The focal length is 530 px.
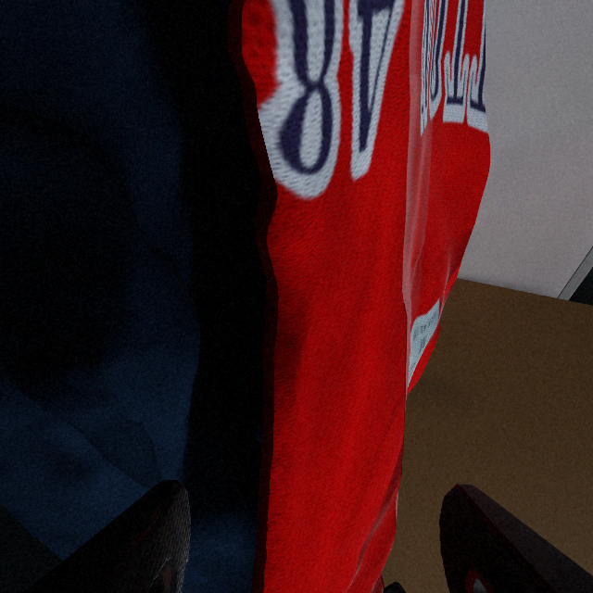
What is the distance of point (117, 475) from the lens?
15.1 cm

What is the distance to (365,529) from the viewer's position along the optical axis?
0.153 meters

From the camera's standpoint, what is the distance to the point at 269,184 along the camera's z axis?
0.105 metres

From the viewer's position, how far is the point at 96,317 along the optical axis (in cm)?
11.0

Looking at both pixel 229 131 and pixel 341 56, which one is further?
pixel 229 131

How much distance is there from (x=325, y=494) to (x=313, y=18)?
0.357ft

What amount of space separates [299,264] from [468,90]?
127 mm

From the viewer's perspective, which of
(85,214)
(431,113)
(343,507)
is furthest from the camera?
(431,113)

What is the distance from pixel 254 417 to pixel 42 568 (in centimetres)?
10.5

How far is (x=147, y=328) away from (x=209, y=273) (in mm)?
36

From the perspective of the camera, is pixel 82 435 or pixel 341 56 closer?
pixel 341 56

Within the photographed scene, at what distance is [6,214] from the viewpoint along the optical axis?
87mm

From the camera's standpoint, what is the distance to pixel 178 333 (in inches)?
5.18

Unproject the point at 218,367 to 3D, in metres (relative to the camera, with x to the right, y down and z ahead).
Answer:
(-0.026, 0.023, 0.175)

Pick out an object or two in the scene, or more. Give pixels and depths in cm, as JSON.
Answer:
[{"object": "red shirt", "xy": [336, 197], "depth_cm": 10.9}]

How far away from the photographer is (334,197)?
0.353ft

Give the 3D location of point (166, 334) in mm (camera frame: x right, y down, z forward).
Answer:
(-31, 9, 128)

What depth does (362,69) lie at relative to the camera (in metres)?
0.107
